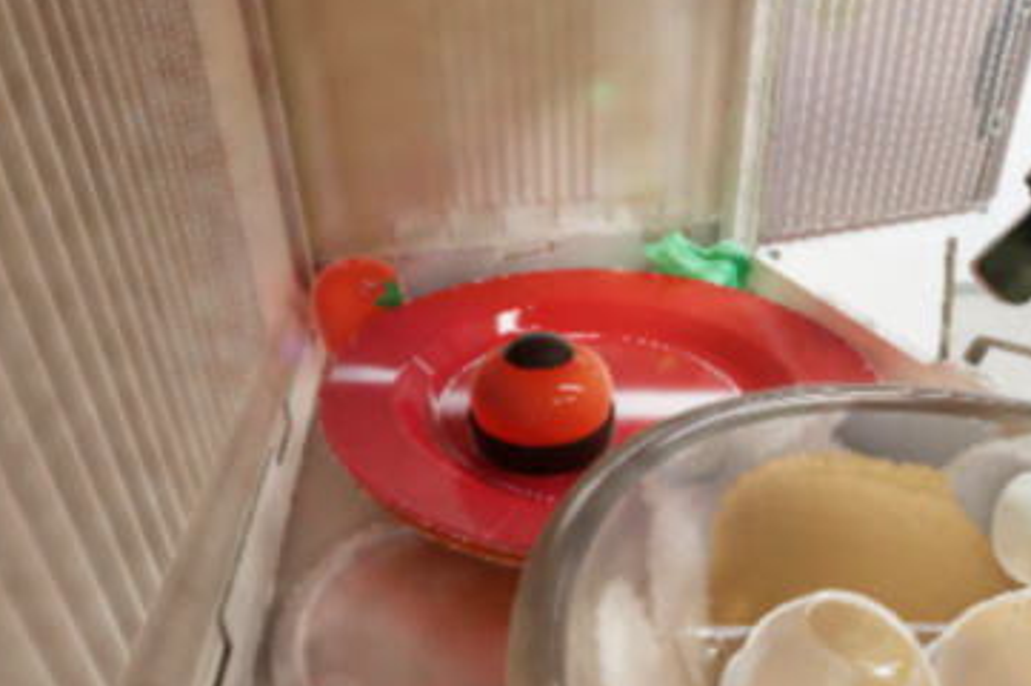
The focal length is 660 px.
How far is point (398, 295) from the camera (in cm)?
38.4
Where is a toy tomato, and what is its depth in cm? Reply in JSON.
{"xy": [358, 284], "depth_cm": 37.1}
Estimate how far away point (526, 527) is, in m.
0.219
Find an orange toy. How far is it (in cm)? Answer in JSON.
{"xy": [552, 387], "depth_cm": 26.2}
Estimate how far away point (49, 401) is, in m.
0.132
